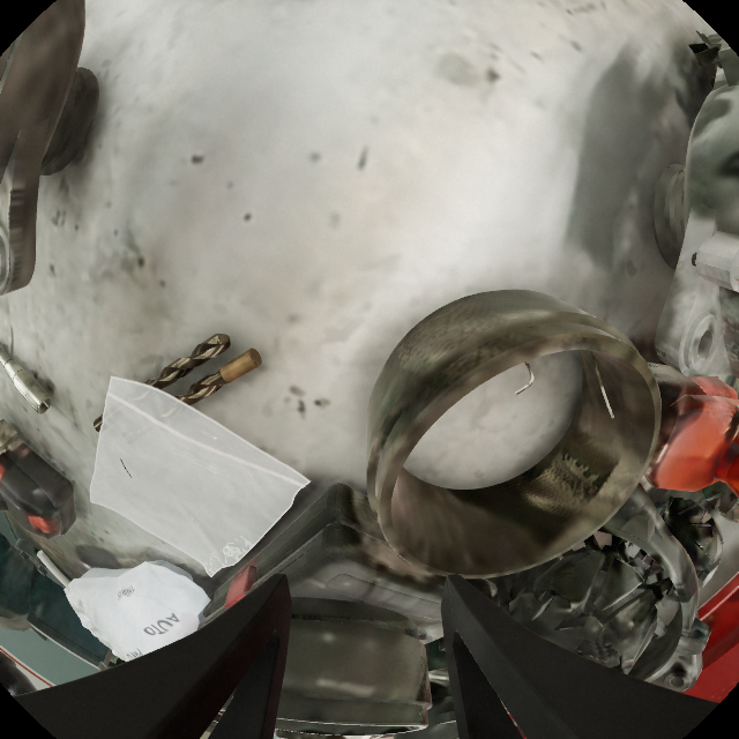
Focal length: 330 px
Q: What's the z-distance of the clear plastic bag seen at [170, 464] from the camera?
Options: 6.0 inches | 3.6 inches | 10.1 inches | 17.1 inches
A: 6.0 inches
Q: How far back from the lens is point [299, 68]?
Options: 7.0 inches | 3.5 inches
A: 3.5 inches
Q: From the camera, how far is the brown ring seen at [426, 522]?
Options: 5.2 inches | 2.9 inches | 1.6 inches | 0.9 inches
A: 5.2 inches
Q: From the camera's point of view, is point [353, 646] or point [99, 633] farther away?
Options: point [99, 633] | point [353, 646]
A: point [99, 633]
